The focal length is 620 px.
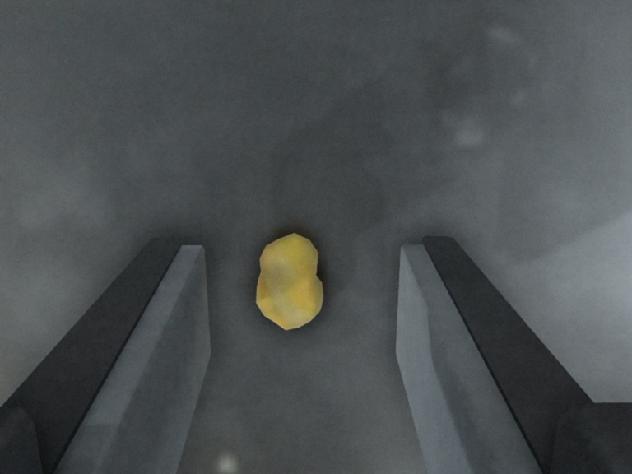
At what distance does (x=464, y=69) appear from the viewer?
9.3cm

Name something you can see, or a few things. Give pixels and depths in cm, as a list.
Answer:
- yellow dough crumb [291, 290]: 9.7 cm

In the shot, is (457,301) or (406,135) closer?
(457,301)

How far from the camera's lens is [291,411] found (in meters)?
0.111

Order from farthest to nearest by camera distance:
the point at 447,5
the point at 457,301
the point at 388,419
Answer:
the point at 388,419
the point at 447,5
the point at 457,301

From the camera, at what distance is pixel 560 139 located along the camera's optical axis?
3.79 inches

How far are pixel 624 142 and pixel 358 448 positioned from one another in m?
0.069

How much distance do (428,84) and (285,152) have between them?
0.078 ft

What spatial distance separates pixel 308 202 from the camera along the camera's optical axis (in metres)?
0.099

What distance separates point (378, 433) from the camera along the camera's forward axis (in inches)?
4.44

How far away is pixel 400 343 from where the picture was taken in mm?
87

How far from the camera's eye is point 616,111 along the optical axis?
0.312 ft

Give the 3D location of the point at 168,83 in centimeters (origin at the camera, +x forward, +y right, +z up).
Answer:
(9.3, -2.2, 2.3)

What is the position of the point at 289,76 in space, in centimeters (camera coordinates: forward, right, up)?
(9.3, -0.4, 2.4)

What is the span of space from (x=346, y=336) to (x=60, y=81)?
0.198ft

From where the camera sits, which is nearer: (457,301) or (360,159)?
(457,301)

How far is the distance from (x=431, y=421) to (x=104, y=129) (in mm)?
64

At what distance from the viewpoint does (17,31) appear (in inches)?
3.55
